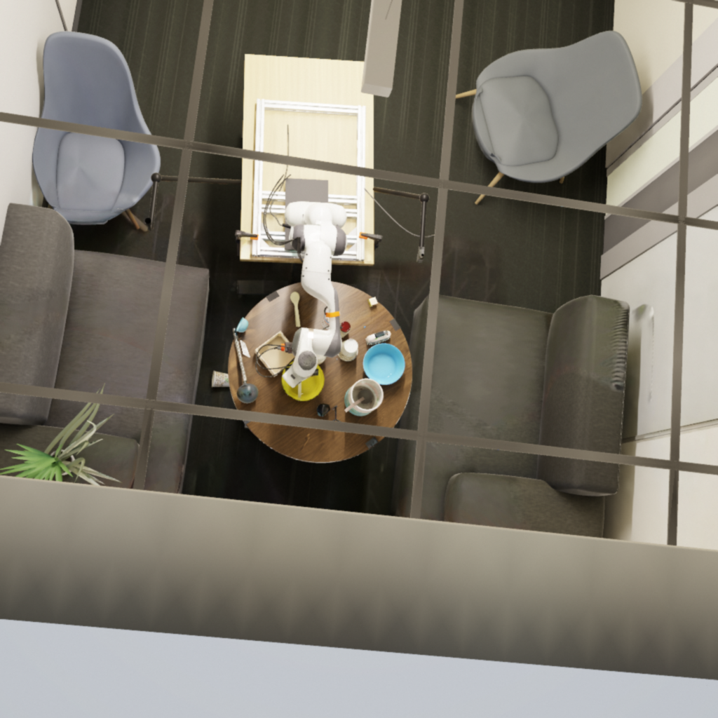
the gray chair near (512, 142) distance from lens = 4.90 m
pixel (178, 210) vs the potted plant near (58, 458) farther = the potted plant near (58, 458)
distance from camera to the ladle near (249, 393) = 3.70 m
real distance the ladle near (249, 393) to the gray chair near (512, 142) = 2.17 m
distance camera to the blue bowl near (392, 362) = 3.88 m
pixel (526, 348) depth = 4.67 m
further back: pixel (525, 468) or pixel (353, 327) = pixel (525, 468)
Euclidean the blue bowl near (392, 362)–the potted plant near (58, 458) = 1.45 m
